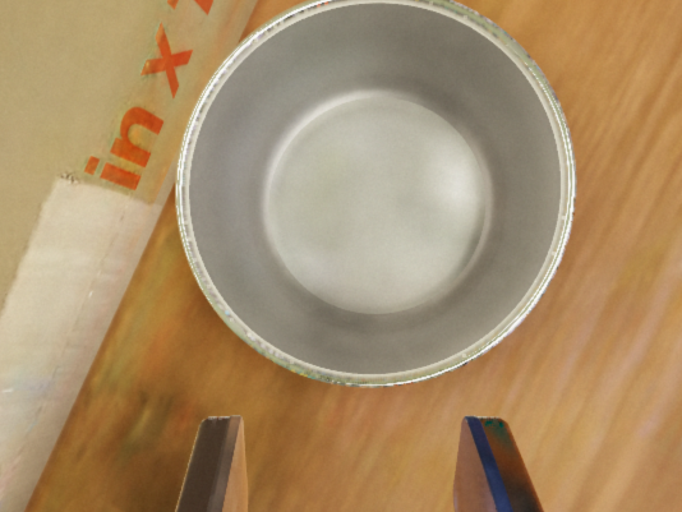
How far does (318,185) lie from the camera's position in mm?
215

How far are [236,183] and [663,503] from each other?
194 mm

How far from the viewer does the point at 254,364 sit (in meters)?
0.218

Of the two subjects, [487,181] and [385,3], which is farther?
[487,181]

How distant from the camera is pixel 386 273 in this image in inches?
8.30

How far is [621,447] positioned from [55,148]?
23.0 cm

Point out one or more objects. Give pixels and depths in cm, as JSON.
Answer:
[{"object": "silver metal bowl", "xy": [364, 124], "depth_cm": 21.3}]

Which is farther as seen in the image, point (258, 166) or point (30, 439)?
point (30, 439)

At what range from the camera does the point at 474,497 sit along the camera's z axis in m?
0.086

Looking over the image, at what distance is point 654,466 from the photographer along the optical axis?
0.200m

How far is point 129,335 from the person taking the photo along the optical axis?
0.224 m

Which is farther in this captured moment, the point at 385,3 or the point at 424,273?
the point at 424,273

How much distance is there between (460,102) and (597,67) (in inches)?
2.05

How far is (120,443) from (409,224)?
5.83 inches

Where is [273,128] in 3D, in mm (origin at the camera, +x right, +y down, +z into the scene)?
(-26, -49, 210)

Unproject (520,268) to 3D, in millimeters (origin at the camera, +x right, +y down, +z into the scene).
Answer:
(58, 4, 179)

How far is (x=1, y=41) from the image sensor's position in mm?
163

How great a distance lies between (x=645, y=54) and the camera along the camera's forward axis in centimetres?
20.4
